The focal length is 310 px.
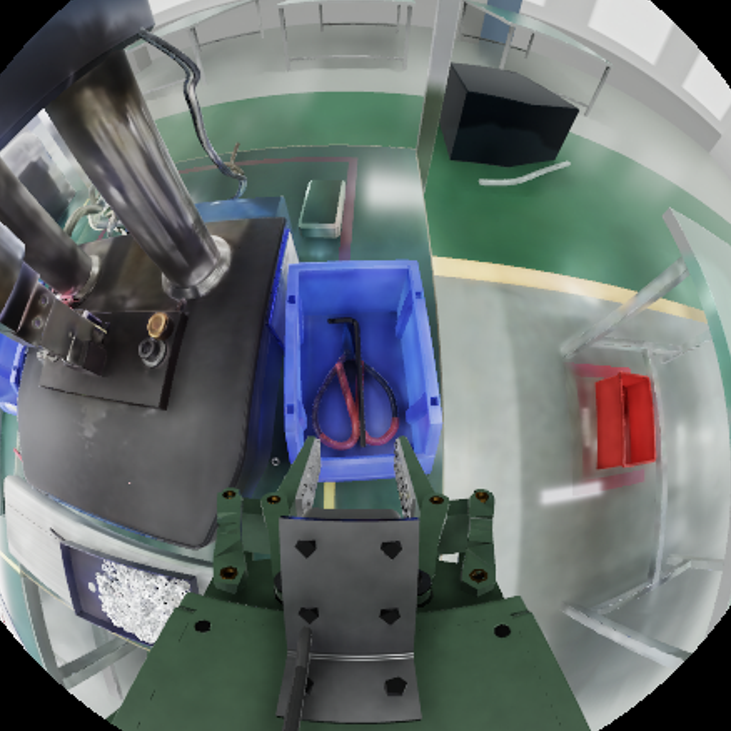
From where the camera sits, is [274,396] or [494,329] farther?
[494,329]

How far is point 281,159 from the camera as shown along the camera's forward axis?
0.42 metres

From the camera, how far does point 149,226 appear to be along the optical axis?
164mm

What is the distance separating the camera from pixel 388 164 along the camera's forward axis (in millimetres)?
416

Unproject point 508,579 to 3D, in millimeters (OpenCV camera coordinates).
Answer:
(542, 826, 909)

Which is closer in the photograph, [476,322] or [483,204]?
[476,322]

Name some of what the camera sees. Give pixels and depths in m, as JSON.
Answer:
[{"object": "small box", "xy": [326, 224], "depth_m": 0.340}, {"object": "dark purple tray", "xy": [85, 566], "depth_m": 0.197}, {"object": "blue bin", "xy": [404, 329], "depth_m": 0.296}, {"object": "black plate", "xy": [112, 351], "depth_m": 0.215}, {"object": "red plastic crate", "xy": [630, 411], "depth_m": 1.093}]

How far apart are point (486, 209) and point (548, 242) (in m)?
0.39

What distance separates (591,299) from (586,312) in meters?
0.11

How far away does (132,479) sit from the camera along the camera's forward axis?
19.4 centimetres

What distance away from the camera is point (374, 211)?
0.38m

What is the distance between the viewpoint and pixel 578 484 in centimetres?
101.7

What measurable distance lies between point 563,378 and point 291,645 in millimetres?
1410

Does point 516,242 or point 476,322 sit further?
point 516,242

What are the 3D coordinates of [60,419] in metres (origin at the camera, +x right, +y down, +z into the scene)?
(-0.305, 0.061, 0.203)

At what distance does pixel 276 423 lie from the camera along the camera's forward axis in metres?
0.29

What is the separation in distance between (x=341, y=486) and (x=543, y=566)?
1.19m

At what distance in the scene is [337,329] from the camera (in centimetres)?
32.3
